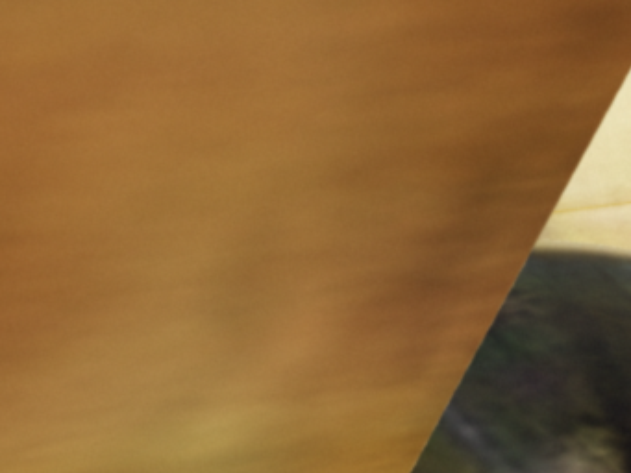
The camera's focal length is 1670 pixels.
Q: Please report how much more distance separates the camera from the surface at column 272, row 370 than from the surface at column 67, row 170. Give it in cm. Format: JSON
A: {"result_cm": 3.7}
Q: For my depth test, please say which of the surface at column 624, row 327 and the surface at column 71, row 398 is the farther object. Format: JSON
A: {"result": "surface at column 624, row 327"}
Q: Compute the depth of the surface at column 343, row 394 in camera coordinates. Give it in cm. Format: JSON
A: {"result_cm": 19.0}
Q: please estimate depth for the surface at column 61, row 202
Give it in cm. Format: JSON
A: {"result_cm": 14.6}
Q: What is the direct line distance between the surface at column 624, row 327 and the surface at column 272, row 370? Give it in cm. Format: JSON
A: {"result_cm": 43.9}
